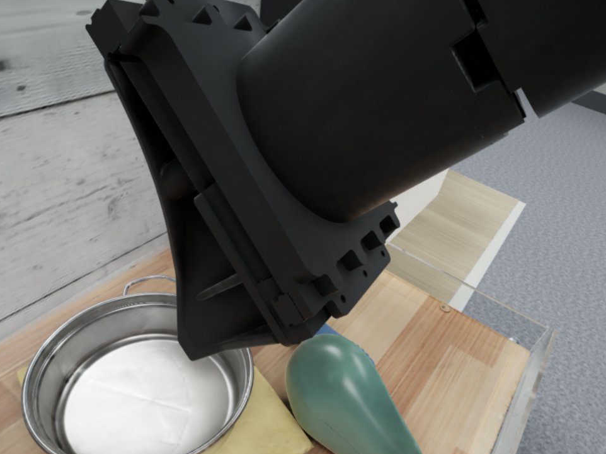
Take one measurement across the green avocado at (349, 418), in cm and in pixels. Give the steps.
Physical size ≈ 4.3 cm
Edges: (314, 438), (391, 396)
Apparent size = √((391 − 314)² + (438 − 396)²) = 88 px
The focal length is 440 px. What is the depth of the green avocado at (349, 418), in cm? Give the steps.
Depth = focal length × physical size ÷ apparent size = 440 × 4.3 ÷ 88 = 21.5 cm
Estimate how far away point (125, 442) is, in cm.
20.7
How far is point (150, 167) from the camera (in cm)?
14.0
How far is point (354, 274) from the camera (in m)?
0.14
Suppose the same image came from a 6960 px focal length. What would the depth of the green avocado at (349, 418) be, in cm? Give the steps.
Depth = focal length × physical size ÷ apparent size = 6960 × 4.3 ÷ 88 = 340.1 cm
